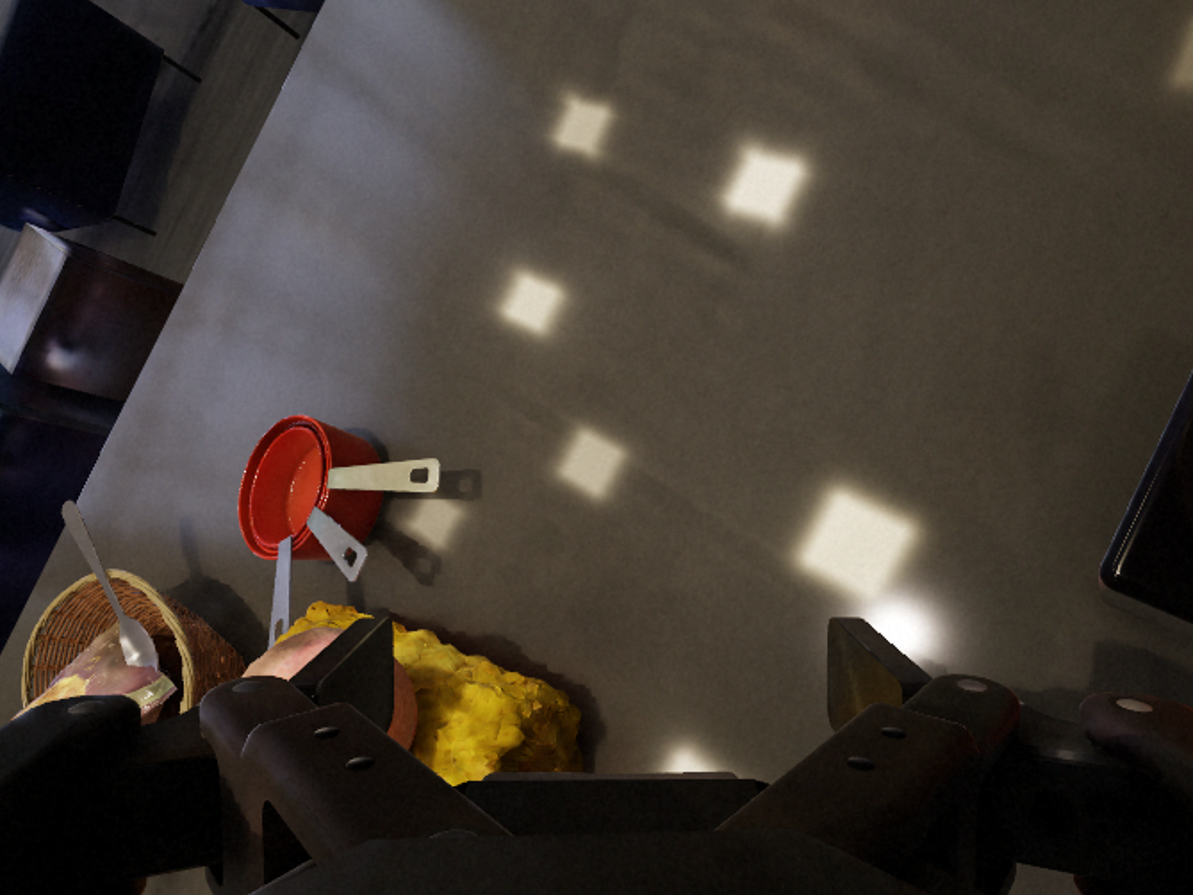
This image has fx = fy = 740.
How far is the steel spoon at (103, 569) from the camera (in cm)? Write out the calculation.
Real span: about 12.9 cm
Endpoints: (74, 503), (145, 666)
Span in pixels = sqrt((145 - 74)^2 + (666 - 503)^2) = 178 px
Distance = focal length * real span / span in pixels = 740 * 12.9 / 178 = 53.6 cm
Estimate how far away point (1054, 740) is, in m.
0.097
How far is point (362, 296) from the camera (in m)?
0.552
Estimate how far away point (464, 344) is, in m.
0.482
